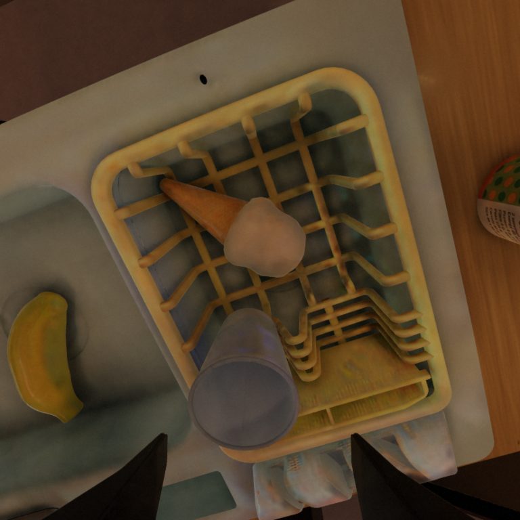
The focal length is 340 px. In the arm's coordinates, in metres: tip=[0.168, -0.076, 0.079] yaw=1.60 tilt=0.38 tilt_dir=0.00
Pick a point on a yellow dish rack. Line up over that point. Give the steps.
Yellow dish rack: pixel (332, 376)
Going straight down, the gripper lands at: (260, 336)
Offset right in the image ≈ 0.043 m
Offset up in the image ≈ -0.015 m
Image right, in the arm's axes = (cos(yaw), sin(yaw)) = (cos(1.60), sin(1.60)) = (-0.029, 1.000)
Image up, in the arm's axes = (-sin(yaw), cos(yaw)) = (-1.000, -0.029)
Move = offset right · image right + offset up · image up = 0.043 · (-0.029, 1.000) + (-0.015) · (-1.000, -0.029) = (0.014, 0.043) m
Target = tip + move = (0.168, -0.076) + (0.014, 0.043) = (0.182, -0.033) m
Length of the move = √(0.014² + 0.043²) = 0.045 m
Lined up already (within 0.02 m)? 0.045 ≥ 0.02, so no
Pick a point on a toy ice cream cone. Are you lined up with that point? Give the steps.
Toy ice cream cone: pixel (246, 226)
Going straight down, the gripper lands at: (260, 336)
Offset right in the image ≈ -0.008 m
Offset up in the image ≈ 0.075 m
Image right, in the arm's axes = (cos(yaw), sin(yaw)) = (cos(1.60), sin(1.60)) = (-0.029, 1.000)
Image up, in the arm's axes = (-sin(yaw), cos(yaw)) = (-1.000, -0.029)
Move = offset right · image right + offset up · image up = -0.008 · (-0.029, 1.000) + 0.075 · (-1.000, -0.029) = (-0.075, -0.010) m
Target = tip + move = (0.168, -0.076) + (-0.075, -0.010) = (0.093, -0.086) m
Length of the move = √((-0.075)² + (-0.010)²) = 0.076 m
Lined up (within 0.02 m)? 0.076 ≥ 0.02, so no
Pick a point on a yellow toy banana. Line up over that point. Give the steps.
Yellow toy banana: pixel (36, 319)
Going straight down, the gripper lands at: (260, 336)
Offset right in the image ≈ -0.146 m
Offset up in the image ≈ 0.008 m
Image right, in the arm's axes = (cos(yaw), sin(yaw)) = (cos(1.60), sin(1.60)) = (-0.029, 1.000)
Image up, in the arm's axes = (-sin(yaw), cos(yaw)) = (-1.000, -0.029)
Move = offset right · image right + offset up · image up = -0.146 · (-0.029, 1.000) + 0.008 · (-1.000, -0.029) = (-0.004, -0.146) m
Target = tip + move = (0.168, -0.076) + (-0.004, -0.146) = (0.164, -0.222) m
Length of the move = √((-0.004)² + (-0.146)²) = 0.146 m
Lined up already (within 0.02 m)? 0.146 ≥ 0.02, so no
